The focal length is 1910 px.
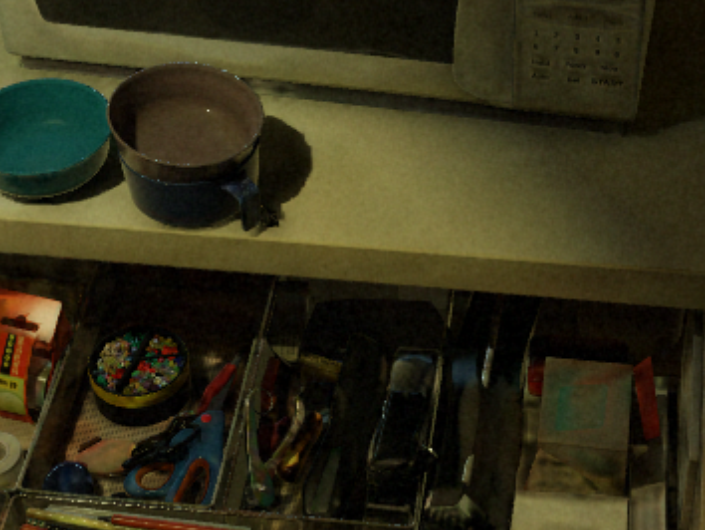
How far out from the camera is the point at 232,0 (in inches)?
58.17

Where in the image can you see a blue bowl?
[62, 118]

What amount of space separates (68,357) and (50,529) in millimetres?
173

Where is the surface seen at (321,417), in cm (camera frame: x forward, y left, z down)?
(154.8, 2.5, 12.4)

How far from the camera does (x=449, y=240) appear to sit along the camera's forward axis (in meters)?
1.420

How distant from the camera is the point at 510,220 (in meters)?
1.433

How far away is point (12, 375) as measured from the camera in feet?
5.072

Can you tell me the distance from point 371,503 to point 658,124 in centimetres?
37.4

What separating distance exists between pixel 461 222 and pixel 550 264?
3.08 inches

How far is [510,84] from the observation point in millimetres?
1476

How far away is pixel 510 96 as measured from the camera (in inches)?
58.51

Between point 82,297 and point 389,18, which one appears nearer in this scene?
point 389,18

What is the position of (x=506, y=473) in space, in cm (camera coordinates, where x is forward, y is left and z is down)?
(146.1, -11.8, 15.9)

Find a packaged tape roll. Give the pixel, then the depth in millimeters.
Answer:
(4, 373), 1547 millimeters

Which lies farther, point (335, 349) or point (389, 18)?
point (335, 349)

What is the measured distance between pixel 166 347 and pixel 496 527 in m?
0.329

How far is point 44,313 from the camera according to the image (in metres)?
1.549

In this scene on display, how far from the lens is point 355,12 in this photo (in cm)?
146.3

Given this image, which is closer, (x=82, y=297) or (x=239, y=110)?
(x=239, y=110)
